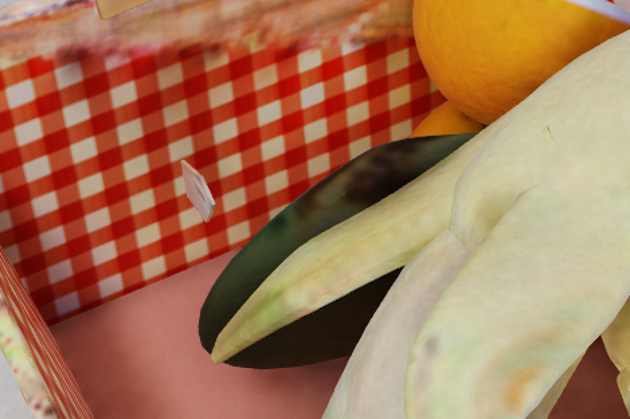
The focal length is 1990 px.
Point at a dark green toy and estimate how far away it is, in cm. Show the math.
Position in the image: (255, 262)
Edges: (199, 320), (424, 135)
Size in pixels = √((424 - 199)² + (320 - 135)²) = 291 px
True size ≈ 6.4 cm
Distance from the camera = focal length · true size / size in pixels = 1990 · 6.4 / 291 = 43.8 cm
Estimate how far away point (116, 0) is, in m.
0.423
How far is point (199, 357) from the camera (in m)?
0.475
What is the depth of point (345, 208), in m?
0.415
